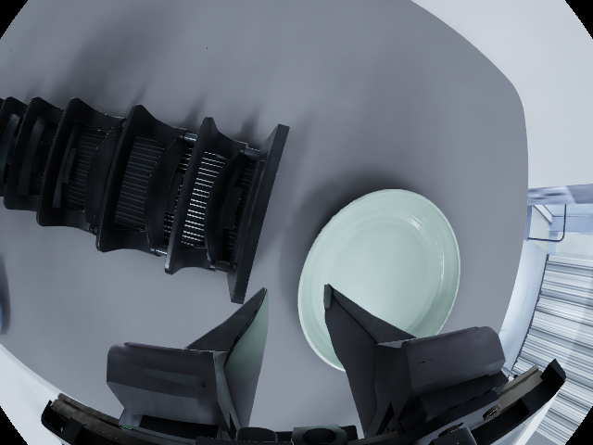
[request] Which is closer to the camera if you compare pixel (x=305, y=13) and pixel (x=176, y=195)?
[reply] Going with pixel (x=176, y=195).
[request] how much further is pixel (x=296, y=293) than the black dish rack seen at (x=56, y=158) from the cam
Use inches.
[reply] Pixel (x=296, y=293) sits 4.4 in further back.
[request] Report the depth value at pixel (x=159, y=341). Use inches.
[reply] Around 7.9 in.
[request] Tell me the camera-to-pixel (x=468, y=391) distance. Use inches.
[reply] 1.4 in or so.
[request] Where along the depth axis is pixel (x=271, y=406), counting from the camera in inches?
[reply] 8.9 in, roughly.
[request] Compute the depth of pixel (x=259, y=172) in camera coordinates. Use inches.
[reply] Depth: 7.1 in.
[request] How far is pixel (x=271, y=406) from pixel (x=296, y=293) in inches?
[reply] About 5.9 in, straight-line.
